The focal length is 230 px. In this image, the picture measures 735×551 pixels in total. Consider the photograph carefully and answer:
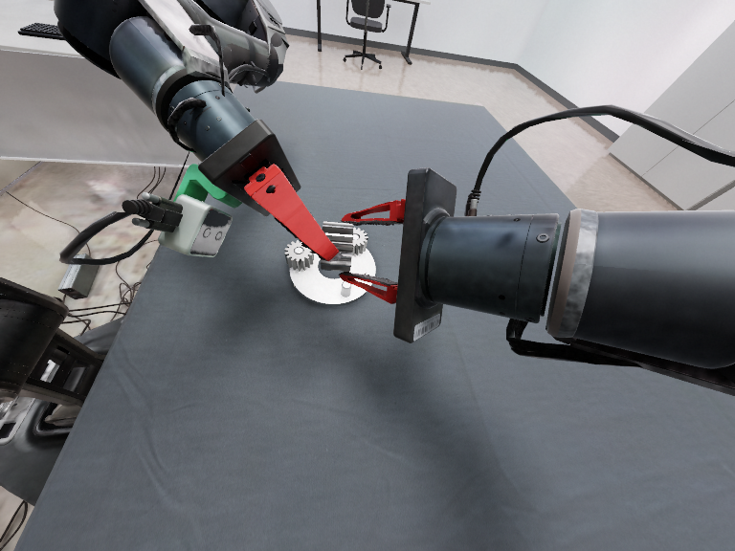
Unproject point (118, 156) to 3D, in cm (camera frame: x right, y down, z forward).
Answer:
(-121.7, -58.2, 112.6)

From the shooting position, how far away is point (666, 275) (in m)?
0.078

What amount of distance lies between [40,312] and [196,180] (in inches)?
21.56

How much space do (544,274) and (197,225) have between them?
21.8cm

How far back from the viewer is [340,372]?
0.961 ft

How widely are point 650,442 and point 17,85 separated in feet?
6.573

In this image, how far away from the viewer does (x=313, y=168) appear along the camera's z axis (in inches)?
20.71

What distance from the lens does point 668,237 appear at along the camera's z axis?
80mm

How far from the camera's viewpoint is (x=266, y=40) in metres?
0.314

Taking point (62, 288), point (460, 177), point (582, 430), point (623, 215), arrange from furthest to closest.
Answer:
point (62, 288), point (460, 177), point (582, 430), point (623, 215)

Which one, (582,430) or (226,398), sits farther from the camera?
(582,430)

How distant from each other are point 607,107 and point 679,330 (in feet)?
0.360

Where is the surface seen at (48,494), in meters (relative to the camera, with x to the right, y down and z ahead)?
(-0.283, 0.194, 0.204)

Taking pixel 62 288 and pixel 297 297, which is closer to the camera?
pixel 297 297

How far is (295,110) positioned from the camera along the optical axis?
2.206 feet

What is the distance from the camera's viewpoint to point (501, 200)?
55.8 centimetres

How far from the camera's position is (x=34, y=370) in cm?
47.8
